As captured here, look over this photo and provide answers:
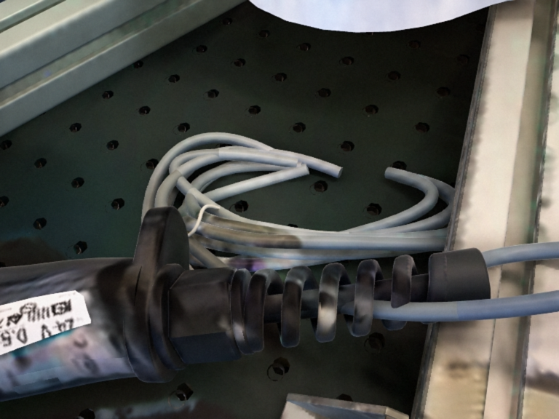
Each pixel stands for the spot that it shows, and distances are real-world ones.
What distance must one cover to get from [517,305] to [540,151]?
0.09 m

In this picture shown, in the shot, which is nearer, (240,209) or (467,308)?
(467,308)

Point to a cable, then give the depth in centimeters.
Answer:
[474, 313], 12.7 centimeters

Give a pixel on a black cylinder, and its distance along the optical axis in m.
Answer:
[155,292], 0.145 m

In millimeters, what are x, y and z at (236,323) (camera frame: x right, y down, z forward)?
(-12, 31, 141)

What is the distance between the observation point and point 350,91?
0.26 meters

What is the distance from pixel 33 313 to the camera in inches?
5.79

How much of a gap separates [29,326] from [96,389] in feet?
0.18

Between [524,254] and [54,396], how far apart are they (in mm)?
167

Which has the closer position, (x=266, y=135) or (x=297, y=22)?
(x=297, y=22)

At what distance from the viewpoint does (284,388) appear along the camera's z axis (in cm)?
18.2

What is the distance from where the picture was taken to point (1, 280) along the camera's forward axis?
6.20 inches

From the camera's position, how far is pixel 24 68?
0.25 m

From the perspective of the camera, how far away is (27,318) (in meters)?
0.15

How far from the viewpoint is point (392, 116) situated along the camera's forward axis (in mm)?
243

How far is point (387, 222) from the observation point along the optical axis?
202mm

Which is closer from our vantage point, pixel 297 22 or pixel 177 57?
pixel 297 22

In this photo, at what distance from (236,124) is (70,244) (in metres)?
0.09

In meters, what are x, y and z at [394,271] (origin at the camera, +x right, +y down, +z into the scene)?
(0.031, 0.017, 0.139)
